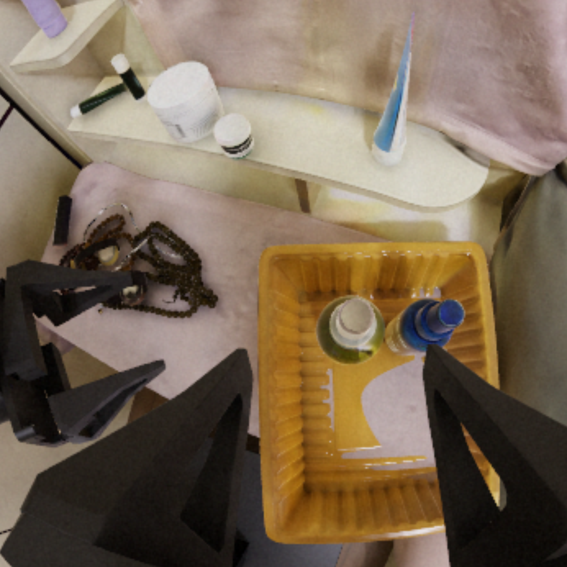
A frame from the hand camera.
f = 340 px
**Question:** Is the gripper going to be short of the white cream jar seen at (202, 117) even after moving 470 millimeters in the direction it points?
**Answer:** No.

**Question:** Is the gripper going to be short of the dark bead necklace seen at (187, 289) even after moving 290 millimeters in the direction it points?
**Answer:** No.

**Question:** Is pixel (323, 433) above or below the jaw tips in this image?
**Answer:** Below.

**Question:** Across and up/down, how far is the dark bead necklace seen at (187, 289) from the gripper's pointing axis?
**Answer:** 158 millimeters to the left; 109 millimeters down.

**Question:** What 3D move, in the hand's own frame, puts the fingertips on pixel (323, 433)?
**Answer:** 10 millimeters to the left; 219 millimeters down; 119 millimeters forward.

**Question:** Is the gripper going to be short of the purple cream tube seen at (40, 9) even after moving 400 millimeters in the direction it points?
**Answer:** No.

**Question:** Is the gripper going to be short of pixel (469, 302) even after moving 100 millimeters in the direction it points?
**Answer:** Yes.

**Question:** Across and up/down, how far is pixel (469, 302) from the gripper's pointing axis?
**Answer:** 128 millimeters to the right; 97 millimeters down.

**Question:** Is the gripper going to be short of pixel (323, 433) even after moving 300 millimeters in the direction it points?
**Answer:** No.

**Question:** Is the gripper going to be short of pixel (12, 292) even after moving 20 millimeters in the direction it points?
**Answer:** Yes.

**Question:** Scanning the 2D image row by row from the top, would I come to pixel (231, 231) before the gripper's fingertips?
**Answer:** Yes.

